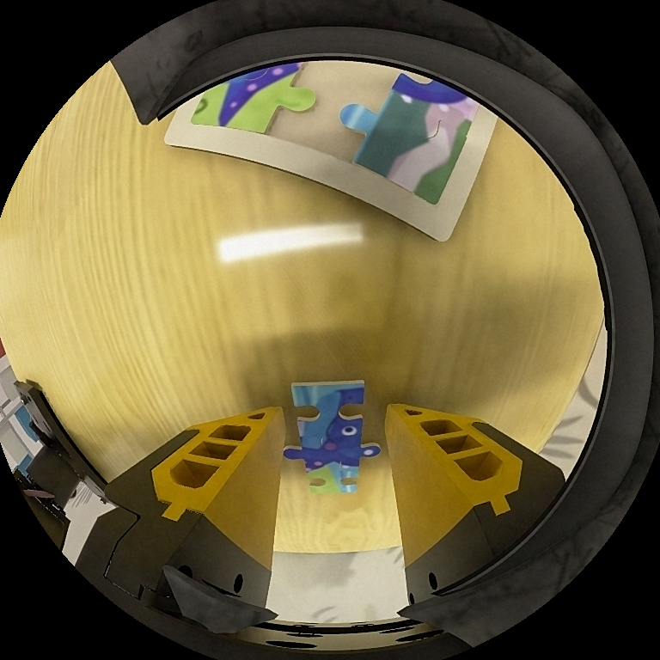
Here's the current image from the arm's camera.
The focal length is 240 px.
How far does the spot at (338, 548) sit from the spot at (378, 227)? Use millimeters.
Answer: approx 304 mm
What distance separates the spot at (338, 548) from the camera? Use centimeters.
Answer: The depth is 19.1 cm.
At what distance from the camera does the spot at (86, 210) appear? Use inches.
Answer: 2.3 in from the camera.
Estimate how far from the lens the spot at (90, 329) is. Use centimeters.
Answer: About 8.1 cm.
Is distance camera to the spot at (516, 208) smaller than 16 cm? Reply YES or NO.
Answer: YES
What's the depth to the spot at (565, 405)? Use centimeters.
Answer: Approximately 10.9 cm.
